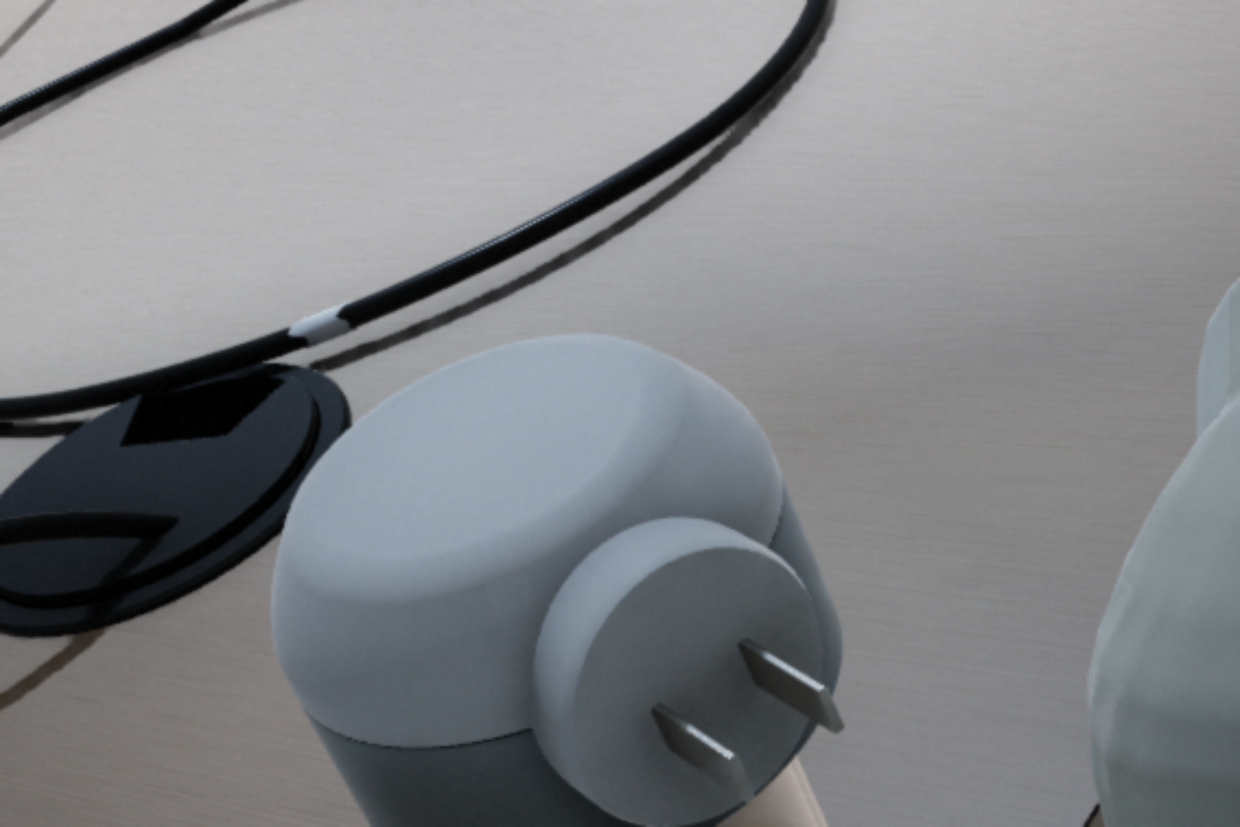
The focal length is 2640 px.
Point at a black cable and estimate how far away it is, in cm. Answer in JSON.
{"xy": [620, 189], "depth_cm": 54.6}
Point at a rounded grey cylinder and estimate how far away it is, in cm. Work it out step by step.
Location: (464, 609)
Opposite edges: (273, 580), (823, 580)
Apparent size = 823 - 273 = 550 px
Physical size ≈ 6.7 cm
Depth = focal length * physical size / apparent size = 2640 * 6.7 / 550 = 32.2 cm
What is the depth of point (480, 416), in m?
0.33
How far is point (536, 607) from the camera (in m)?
0.30
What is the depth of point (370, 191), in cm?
61.2
